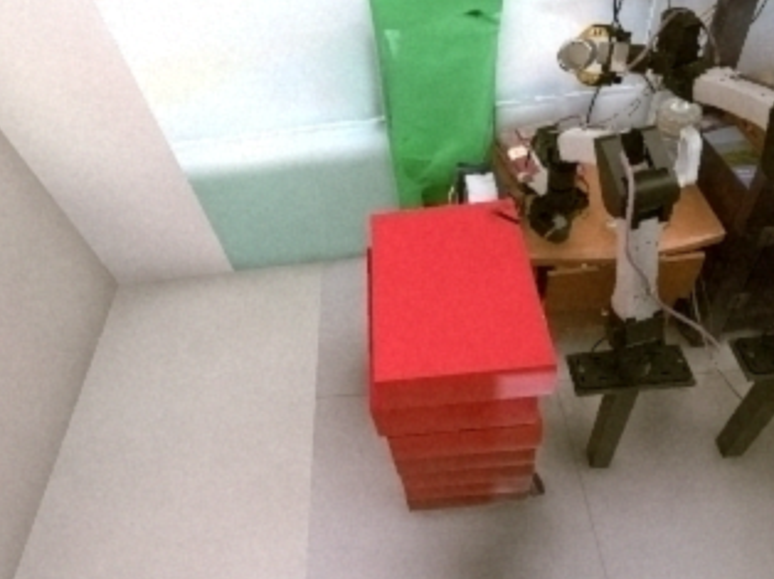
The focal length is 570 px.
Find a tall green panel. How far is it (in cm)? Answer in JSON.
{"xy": [462, 3], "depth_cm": 122.0}
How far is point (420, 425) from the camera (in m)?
0.943
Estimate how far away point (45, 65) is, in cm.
134.9
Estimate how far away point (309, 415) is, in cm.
153.7
